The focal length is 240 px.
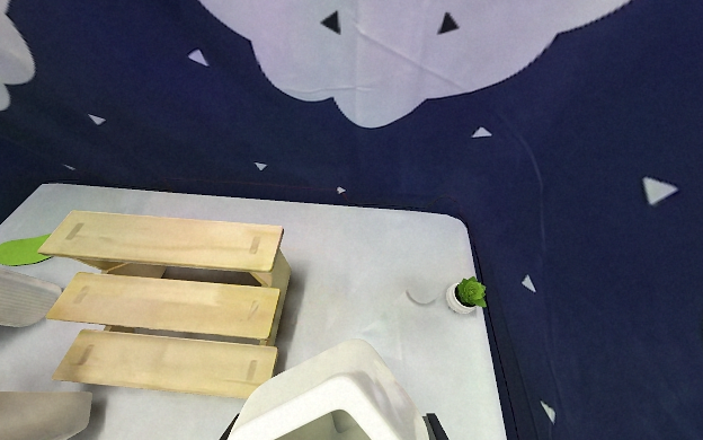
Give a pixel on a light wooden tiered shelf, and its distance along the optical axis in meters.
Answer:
(252, 249), 0.308 meters

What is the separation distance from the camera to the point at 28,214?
1.751ft

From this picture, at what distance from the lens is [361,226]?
1.725 ft

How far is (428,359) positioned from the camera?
390mm

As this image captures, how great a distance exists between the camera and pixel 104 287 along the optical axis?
0.34m

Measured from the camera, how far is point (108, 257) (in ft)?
0.99

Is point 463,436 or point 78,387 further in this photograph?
point 78,387

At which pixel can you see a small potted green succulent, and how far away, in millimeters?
(466, 289), 388 millimeters

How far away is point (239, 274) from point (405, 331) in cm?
33.1

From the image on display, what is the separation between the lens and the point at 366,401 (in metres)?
0.06

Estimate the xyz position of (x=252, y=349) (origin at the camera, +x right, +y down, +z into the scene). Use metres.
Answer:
(-0.145, 0.193, 0.348)

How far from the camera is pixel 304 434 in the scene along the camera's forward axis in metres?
0.15

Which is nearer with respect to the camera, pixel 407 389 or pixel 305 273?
pixel 407 389

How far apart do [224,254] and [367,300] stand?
0.26 meters

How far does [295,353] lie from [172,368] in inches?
6.75

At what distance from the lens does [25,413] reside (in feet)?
0.85

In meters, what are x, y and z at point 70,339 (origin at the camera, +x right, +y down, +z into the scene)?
(-0.478, 0.204, 0.402)

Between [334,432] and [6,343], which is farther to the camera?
[6,343]

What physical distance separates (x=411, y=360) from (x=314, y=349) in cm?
16.3
